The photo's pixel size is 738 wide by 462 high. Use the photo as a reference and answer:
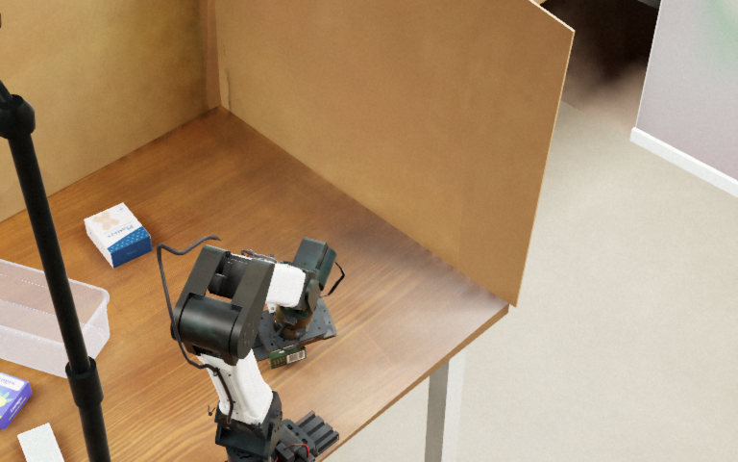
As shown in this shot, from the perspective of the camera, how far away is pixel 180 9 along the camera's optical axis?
213.7 cm

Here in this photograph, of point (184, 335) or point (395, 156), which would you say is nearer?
point (184, 335)

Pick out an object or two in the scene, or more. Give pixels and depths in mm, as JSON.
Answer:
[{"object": "white box", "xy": [46, 447], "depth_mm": 1717}]

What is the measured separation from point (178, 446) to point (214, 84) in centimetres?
85.1

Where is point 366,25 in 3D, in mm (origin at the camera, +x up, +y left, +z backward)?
(336, 4, -1860)

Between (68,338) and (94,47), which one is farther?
(94,47)

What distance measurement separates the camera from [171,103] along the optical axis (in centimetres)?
226.4

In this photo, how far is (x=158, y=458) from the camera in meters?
1.73

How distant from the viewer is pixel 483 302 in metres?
1.97

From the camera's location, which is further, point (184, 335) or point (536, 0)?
point (536, 0)

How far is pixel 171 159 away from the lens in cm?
224.3

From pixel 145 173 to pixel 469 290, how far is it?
2.245ft

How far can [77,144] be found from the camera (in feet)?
7.03

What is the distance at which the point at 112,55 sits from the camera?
2079 mm

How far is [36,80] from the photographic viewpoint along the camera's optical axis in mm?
1985

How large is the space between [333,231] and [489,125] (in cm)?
44.8

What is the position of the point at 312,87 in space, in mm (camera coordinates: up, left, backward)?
(262, 102, -2071)

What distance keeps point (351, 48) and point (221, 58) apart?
0.44 metres
